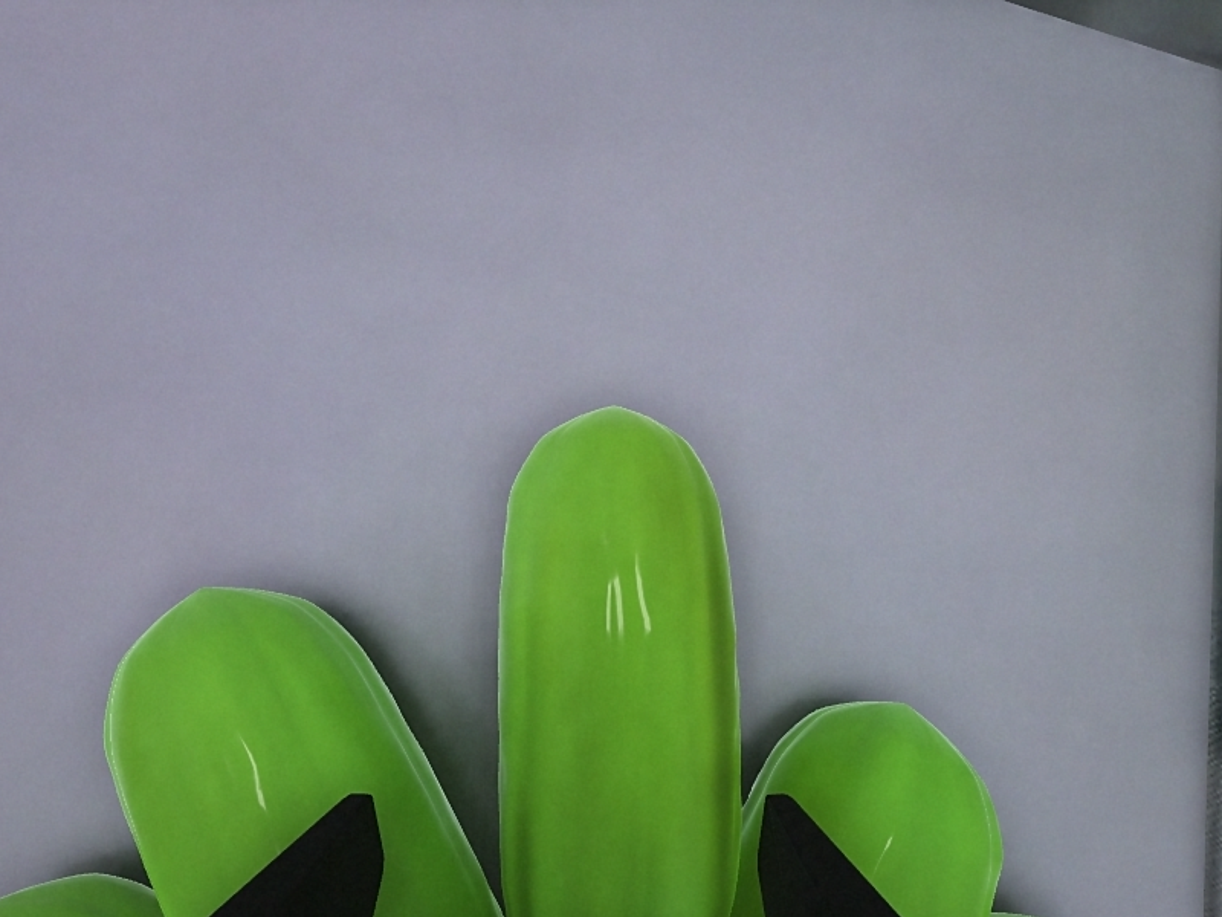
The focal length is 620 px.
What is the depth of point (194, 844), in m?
0.093
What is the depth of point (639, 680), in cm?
10.3
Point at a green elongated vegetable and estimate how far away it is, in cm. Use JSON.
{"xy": [639, 515], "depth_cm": 10.9}
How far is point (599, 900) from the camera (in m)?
0.099
